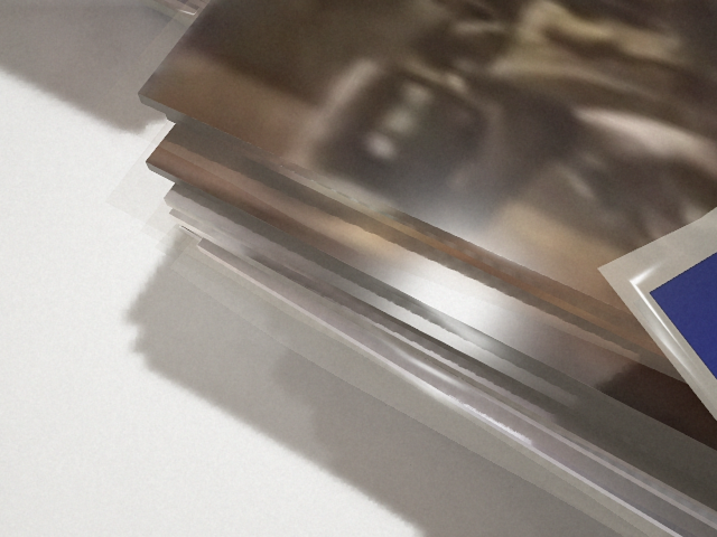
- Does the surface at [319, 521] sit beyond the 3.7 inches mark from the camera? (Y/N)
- Y.
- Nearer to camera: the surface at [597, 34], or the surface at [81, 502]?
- That's the surface at [597, 34].
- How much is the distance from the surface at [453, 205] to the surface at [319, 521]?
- Around 3.7 inches.
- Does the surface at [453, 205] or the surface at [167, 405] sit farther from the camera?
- The more distant is the surface at [167, 405].
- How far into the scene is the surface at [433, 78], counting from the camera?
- Close to 4.7 inches.
